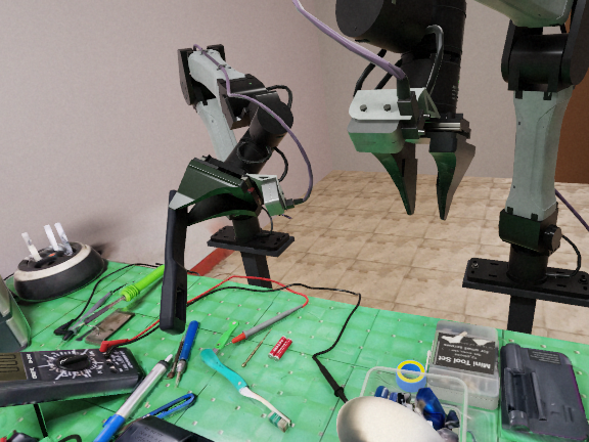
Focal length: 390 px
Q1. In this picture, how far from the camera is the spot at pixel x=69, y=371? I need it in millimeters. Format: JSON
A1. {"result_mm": 557}

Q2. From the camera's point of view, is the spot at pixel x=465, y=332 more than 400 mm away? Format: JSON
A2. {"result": true}

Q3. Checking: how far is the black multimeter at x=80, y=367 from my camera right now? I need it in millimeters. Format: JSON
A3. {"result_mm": 567}

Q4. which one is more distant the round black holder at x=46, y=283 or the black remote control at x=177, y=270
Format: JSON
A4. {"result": "round black holder"}

